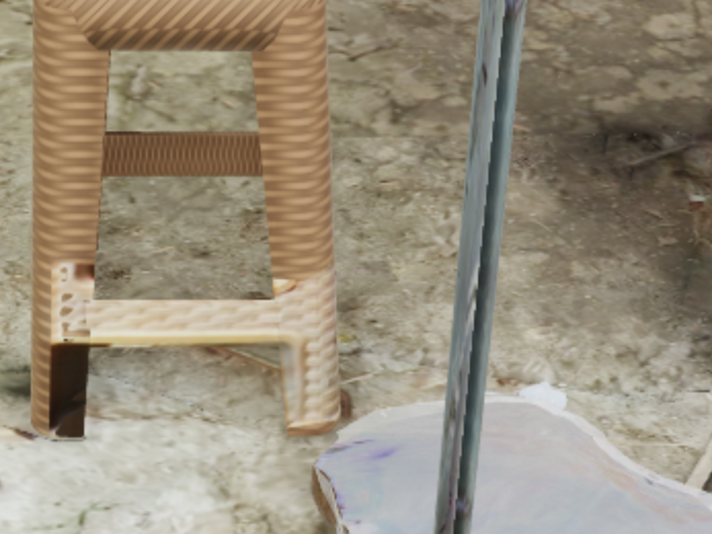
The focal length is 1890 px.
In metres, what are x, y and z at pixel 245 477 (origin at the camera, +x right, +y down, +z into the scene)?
(-0.099, 0.187, 1.682)

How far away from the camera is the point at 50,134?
60.45 inches

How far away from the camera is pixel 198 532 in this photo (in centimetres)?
162.6

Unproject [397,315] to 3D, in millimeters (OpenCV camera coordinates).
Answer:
(41, 48, 1872)

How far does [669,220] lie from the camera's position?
6.621 feet

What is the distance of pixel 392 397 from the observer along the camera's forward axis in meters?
1.775

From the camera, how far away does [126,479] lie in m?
1.673

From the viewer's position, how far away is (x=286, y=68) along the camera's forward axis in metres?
1.511

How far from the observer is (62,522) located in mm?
1629

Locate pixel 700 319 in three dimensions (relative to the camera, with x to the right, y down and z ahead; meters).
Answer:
(0.344, 0.052, 1.888)

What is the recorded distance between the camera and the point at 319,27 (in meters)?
1.505

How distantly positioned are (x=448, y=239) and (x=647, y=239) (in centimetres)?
21.1

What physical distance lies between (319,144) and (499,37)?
0.554 m

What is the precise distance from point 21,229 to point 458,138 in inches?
19.79

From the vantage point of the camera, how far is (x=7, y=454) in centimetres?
169.1
